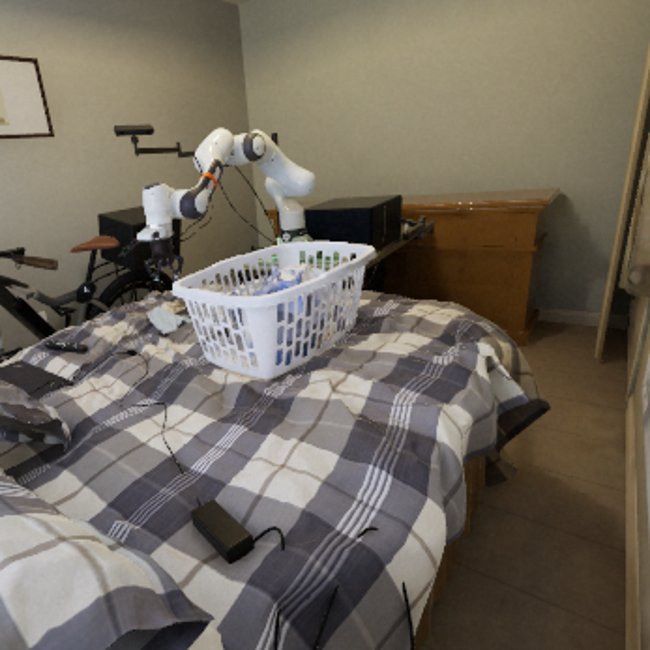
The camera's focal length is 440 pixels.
The white laundry basket near [266, 345] is at a depth of 1.11m.
Of the point at [205, 399] and the bike near [122, 225], the one in front from the camera's view is the point at [205, 399].
The depth of the point at [326, 280] is 1.16m.
The actual distance between the bike near [122, 225] and the point at [577, 547] is close to 2.27m.
The segment joining the white laundry basket near [266, 345] and the point at [326, 280] has a length of 0.23m.
The depth of the point at [221, 268] is 1.38m.
In this image, the depth of the point at [577, 547] is roughly 1.59m.
